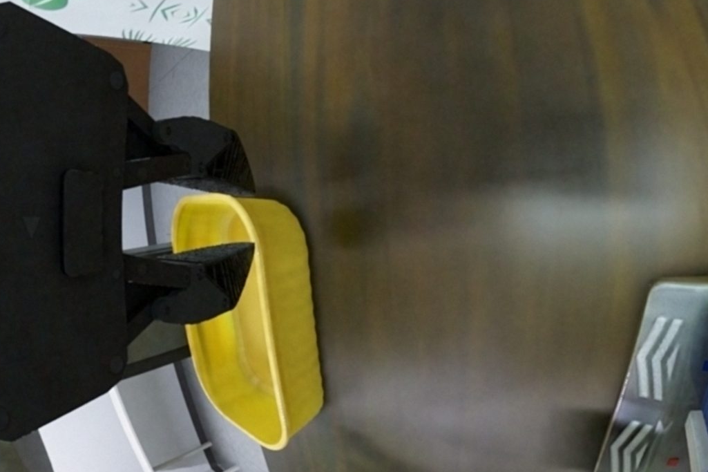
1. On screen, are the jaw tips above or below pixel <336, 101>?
below
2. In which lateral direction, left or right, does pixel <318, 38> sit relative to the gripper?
right
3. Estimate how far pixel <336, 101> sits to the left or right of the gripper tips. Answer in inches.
right 1.5
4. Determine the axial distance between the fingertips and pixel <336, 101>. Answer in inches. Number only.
2.7
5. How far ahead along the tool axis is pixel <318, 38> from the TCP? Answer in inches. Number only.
2.8
